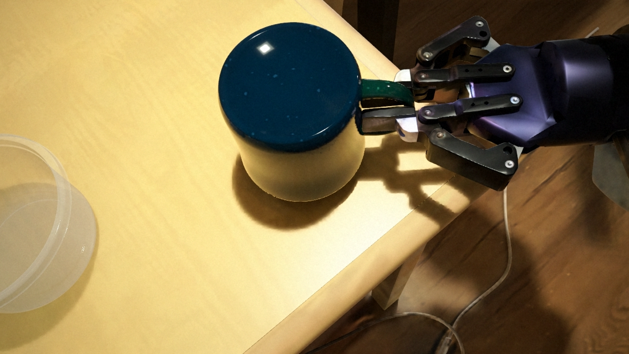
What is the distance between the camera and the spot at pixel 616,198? 35.2 cm.
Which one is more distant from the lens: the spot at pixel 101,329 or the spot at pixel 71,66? The spot at pixel 71,66.
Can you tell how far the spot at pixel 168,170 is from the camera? 42.7 cm.
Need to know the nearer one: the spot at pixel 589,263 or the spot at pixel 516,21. The spot at pixel 589,263.
